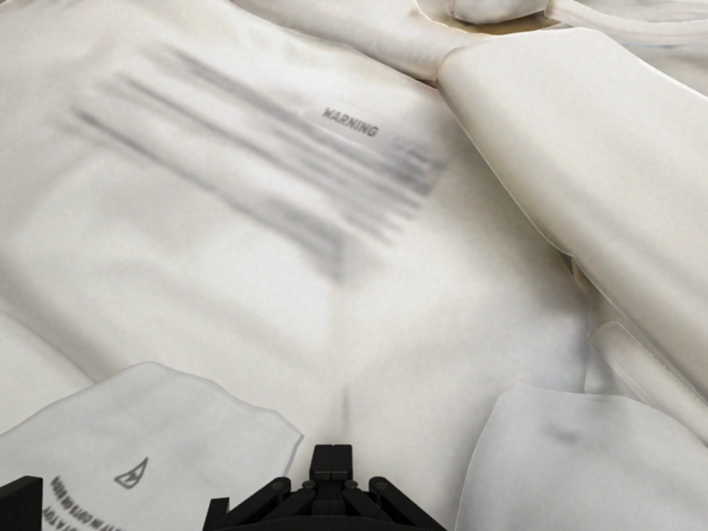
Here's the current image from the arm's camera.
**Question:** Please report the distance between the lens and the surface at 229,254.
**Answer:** About 0.212m.

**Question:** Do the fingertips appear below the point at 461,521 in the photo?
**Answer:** No.

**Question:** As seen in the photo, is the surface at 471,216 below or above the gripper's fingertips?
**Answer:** Above.

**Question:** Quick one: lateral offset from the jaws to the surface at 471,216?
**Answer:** 0.078m to the right.

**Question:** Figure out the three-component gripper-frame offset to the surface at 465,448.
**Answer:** 0.055m to the right, then 0.002m up, then 0.007m forward.

